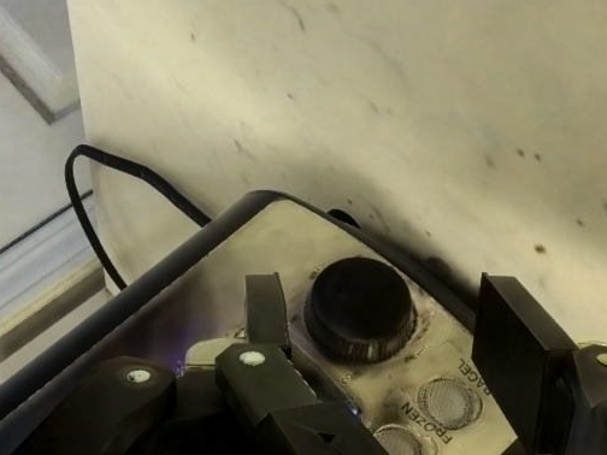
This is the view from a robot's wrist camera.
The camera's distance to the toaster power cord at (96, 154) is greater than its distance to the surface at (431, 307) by 18.7 centimetres.
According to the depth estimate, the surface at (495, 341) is 16.2 centimetres from the camera.
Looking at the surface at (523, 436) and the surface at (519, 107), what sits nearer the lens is the surface at (523, 436).
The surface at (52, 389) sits 20.3 centimetres from the camera.
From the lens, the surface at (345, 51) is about 21.7 centimetres away.
